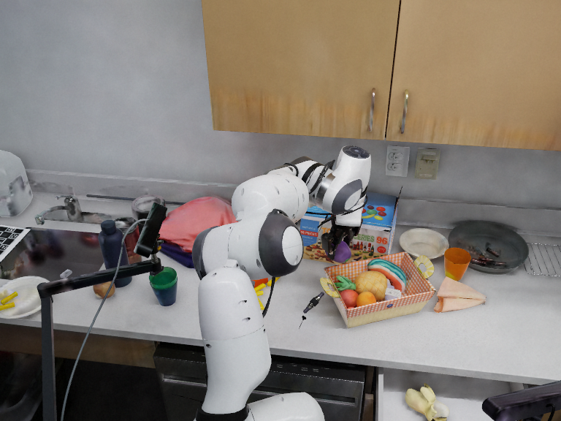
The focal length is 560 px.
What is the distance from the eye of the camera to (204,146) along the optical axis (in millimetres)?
1936

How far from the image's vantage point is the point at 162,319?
5.300 feet

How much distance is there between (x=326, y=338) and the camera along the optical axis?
154.9 cm

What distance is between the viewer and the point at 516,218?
188.9 cm

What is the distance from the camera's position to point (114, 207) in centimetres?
207.4

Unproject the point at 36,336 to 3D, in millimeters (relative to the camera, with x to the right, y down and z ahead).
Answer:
(-733, 378, 1686)

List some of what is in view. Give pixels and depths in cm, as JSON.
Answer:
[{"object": "checkered basket", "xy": [413, 297], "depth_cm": 153.7}, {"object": "purple plush", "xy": [343, 250], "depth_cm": 155.8}]

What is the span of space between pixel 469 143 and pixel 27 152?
1.553 metres

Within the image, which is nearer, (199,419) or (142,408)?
(199,419)

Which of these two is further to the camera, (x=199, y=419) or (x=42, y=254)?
(x=42, y=254)

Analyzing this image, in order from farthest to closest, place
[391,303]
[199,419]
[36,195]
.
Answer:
[36,195]
[391,303]
[199,419]

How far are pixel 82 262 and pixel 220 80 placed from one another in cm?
99.6

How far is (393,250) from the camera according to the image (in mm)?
1853

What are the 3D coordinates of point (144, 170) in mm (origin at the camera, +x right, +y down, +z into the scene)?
(-490, -144, 2034)

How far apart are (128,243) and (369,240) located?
739mm

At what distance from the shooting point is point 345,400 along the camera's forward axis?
1585mm

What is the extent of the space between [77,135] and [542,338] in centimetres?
162.5

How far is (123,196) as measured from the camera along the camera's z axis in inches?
82.53
